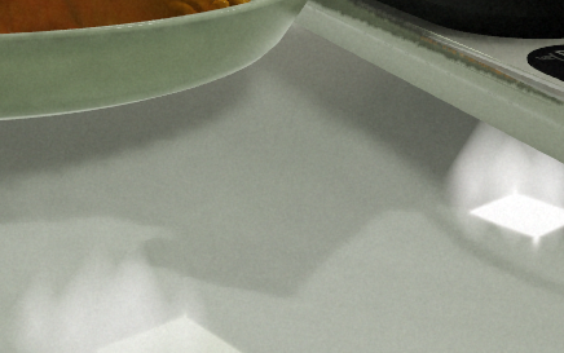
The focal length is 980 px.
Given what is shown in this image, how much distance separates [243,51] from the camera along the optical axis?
0.775 ft

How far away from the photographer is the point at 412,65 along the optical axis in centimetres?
25.3

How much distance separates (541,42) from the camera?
0.756 feet

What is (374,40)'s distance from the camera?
26.6cm

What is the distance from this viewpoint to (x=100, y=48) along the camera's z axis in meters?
0.200

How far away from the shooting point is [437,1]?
23.8 cm

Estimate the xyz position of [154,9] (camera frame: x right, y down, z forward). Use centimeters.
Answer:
(-3.1, -4.1, 23.6)

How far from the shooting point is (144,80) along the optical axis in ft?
0.707

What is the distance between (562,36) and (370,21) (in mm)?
50

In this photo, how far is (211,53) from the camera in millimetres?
224

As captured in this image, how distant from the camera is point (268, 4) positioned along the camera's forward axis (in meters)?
0.229

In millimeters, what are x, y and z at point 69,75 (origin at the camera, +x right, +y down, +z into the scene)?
(-45, -21, 202)

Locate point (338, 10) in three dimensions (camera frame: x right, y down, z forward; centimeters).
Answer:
(1.6, -4.7, 27.6)
